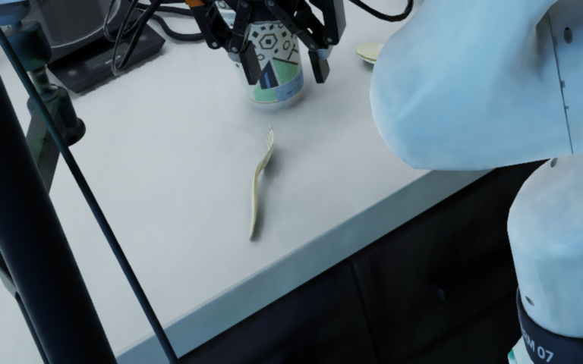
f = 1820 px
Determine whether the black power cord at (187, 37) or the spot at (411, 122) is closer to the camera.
spot at (411, 122)

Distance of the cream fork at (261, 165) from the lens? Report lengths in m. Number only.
1.74

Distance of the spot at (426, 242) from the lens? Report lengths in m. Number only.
1.74

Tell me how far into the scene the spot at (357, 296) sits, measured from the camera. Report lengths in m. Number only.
1.72

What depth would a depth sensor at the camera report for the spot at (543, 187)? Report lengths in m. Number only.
1.29

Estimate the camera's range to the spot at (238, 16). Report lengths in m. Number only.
1.64

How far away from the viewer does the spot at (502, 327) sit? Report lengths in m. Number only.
1.85

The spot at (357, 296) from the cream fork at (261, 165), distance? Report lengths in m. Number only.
0.16

